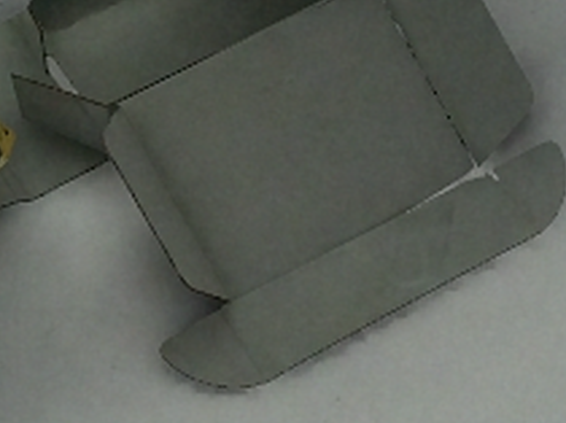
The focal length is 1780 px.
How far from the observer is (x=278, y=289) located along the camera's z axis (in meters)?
0.775

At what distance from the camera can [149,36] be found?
0.846 metres

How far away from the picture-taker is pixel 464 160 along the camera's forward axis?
81.2 cm

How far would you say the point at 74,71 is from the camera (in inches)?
32.92

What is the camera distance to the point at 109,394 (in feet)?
2.471

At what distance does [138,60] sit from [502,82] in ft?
0.558

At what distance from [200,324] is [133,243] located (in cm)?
5.4

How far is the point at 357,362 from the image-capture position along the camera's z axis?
762 millimetres

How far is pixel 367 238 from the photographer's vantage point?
0.790 metres

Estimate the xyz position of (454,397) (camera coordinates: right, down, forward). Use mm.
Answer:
(73, 79, 754)

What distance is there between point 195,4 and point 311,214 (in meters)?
0.133

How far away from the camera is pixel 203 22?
851 mm

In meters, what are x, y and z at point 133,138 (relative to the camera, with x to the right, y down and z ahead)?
(-0.065, -0.031, 0.770)

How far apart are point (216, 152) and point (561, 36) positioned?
0.603 ft

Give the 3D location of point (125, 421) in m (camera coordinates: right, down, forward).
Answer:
(-0.067, 0.089, 0.747)

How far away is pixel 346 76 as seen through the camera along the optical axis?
806mm
